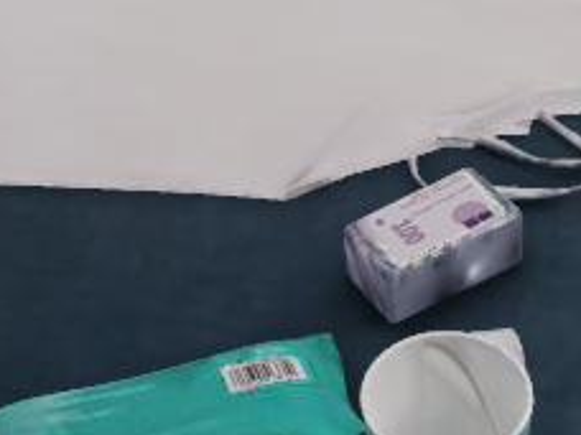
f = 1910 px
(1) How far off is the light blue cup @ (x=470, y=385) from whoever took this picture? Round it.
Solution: around 91 centimeters
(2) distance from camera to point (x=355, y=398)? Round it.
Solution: around 100 centimeters
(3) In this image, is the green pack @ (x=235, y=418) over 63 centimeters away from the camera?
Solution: yes
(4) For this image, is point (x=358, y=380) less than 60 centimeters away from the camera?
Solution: no
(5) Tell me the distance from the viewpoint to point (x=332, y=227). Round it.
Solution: around 109 centimeters
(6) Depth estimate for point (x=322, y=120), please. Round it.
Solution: around 116 centimeters
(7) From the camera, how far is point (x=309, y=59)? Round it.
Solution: around 120 centimeters
